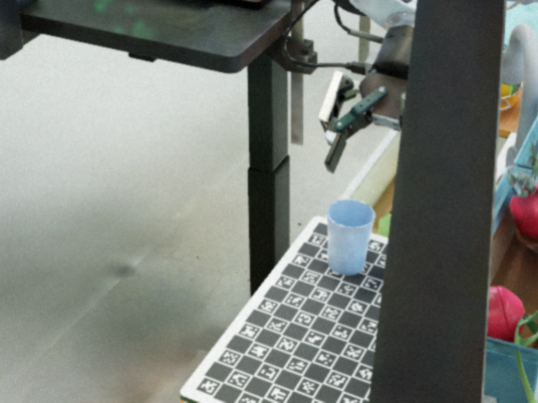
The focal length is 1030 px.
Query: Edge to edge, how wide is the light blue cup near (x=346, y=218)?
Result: 43 millimeters
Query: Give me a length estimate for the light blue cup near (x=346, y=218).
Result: 77 millimeters
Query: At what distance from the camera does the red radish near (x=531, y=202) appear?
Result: 962 millimeters
